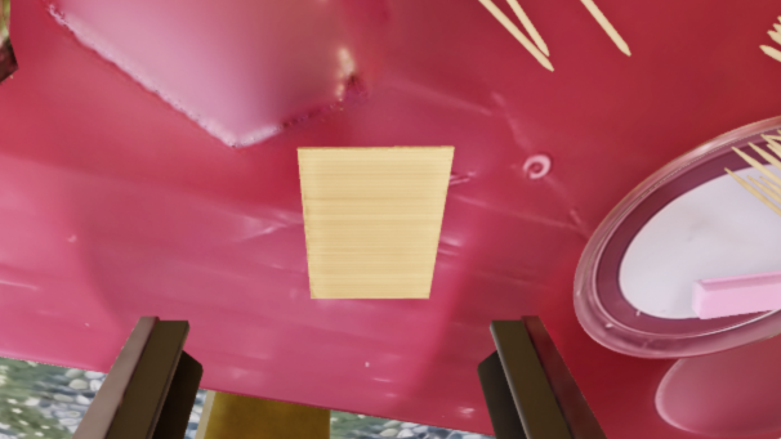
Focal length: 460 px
**Question:** What width must the gripper clear to close on the flat tan wooden panel?
**Answer:** 6.5 centimeters

**Question:** Range to the flat tan wooden panel?
**Answer:** 22.2 centimeters

**Question:** From where this photo was taken, how far away is the clear round plastic dish at pixel [678, 249]?
**Answer:** 22.5 centimeters

